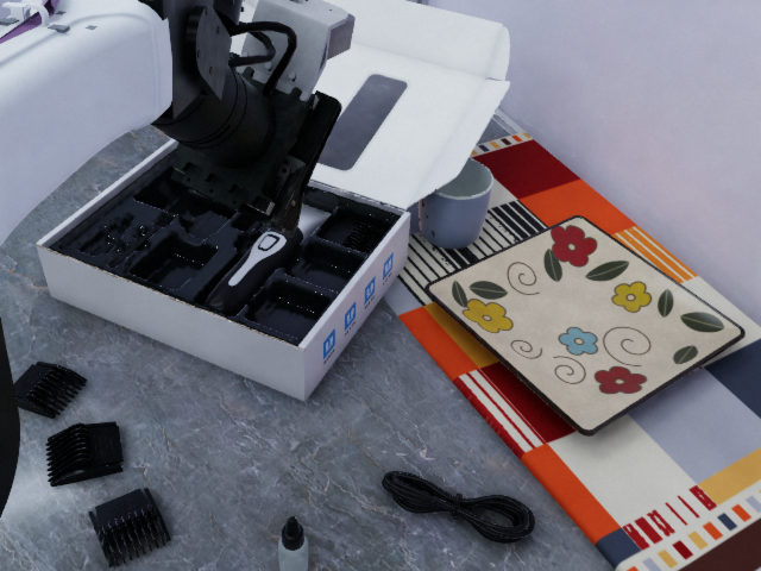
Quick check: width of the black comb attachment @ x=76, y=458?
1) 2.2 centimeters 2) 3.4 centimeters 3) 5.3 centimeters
3
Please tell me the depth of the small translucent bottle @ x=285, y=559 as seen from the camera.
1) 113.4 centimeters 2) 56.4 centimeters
2
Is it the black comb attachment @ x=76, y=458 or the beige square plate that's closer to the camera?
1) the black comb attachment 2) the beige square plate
1
